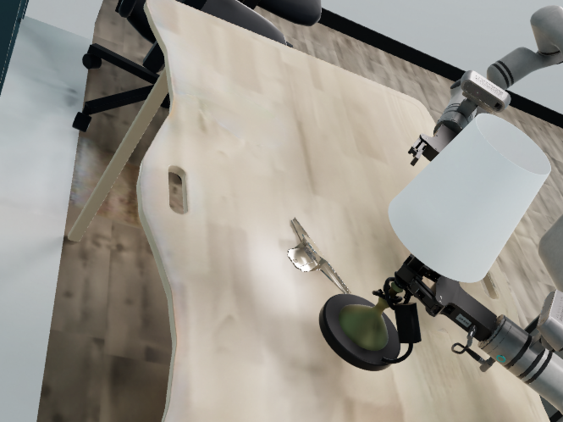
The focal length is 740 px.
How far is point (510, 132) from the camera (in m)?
0.94
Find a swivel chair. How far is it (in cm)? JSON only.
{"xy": [82, 124], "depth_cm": 243.4}
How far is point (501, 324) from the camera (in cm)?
98.7
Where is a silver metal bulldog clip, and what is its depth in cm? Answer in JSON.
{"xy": [306, 263], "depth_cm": 127.9}
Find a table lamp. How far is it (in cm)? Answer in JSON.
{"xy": [441, 233], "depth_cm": 90.3}
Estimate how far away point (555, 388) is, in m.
0.98
